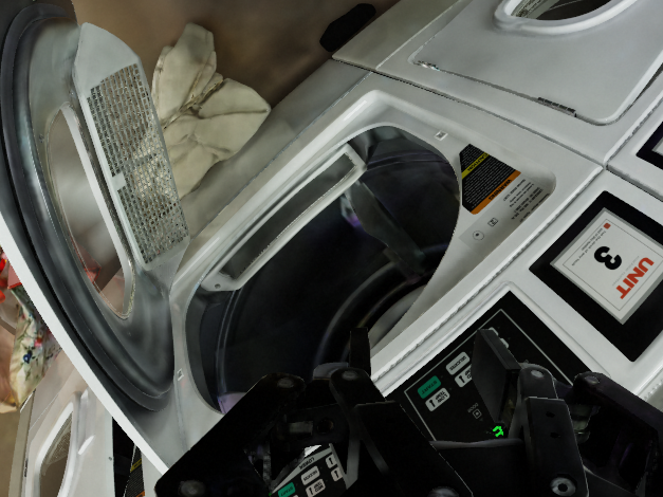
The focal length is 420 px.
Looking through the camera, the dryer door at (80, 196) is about 44.1 cm away.
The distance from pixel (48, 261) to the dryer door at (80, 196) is 19.4 cm.
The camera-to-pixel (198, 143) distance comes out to 97.6 cm.
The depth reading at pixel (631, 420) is 9.0 cm.
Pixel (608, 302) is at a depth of 30.2 cm.
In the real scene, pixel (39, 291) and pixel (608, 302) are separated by 45.6 cm, point to point.
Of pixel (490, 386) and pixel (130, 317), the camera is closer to pixel (490, 386).
